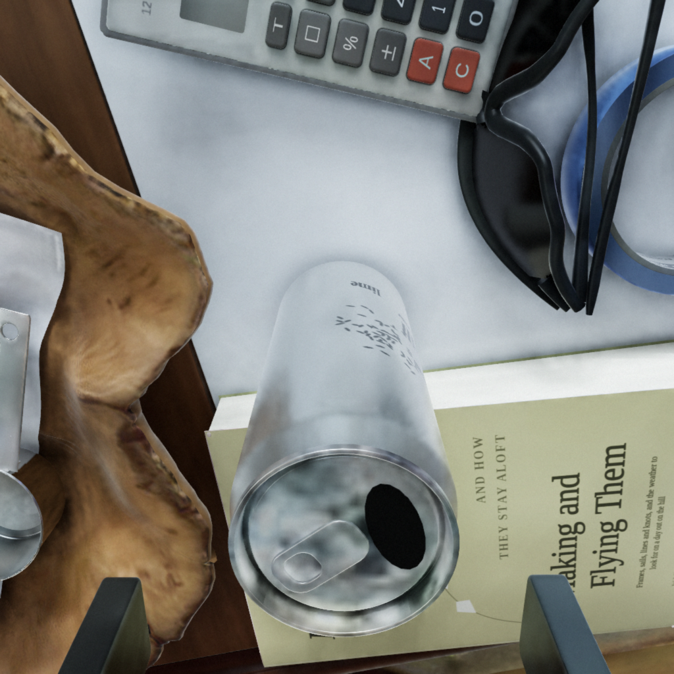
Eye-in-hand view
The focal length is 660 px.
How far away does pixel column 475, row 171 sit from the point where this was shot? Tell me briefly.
It's 25.9 cm away.
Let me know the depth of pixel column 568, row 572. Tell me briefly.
Looks like 30.1 cm.
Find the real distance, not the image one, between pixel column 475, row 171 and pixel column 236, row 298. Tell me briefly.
The distance is about 11.5 cm.
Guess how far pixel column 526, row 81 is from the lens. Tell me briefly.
22.9 cm from the camera.
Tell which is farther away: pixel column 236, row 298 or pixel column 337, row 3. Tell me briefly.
Looks like pixel column 236, row 298.
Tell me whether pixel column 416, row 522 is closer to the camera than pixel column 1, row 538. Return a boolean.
true
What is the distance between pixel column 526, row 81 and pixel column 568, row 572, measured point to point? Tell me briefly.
About 21.4 cm apart.
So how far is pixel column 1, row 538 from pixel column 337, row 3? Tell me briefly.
Approximately 27.2 cm.
